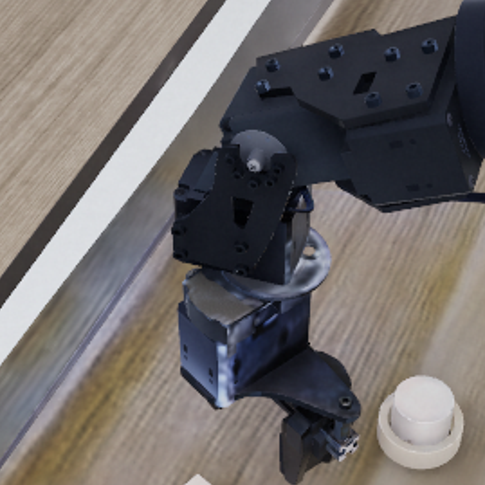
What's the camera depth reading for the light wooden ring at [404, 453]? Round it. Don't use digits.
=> Fifty-six centimetres.
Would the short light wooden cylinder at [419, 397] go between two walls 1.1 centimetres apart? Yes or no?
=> No.
